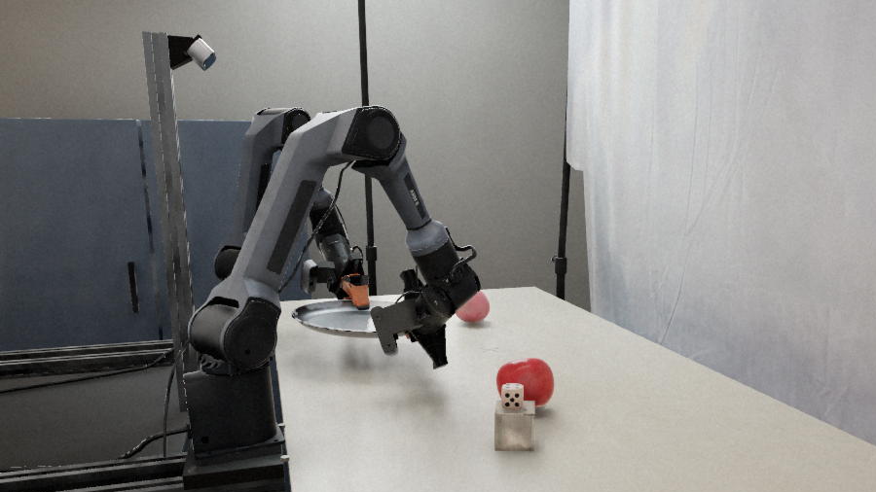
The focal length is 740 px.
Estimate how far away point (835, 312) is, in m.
1.05
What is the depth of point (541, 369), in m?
1.00
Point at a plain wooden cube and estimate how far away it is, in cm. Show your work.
Pixel: (517, 427)
Opposite edges: (494, 425), (534, 425)
Span in pixels = 534 - 494 = 40 px
True span ≈ 4.8 cm
Distance = focal length · true span / span in pixels = 740 · 4.8 / 40 = 88.8 cm
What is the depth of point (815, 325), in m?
1.09
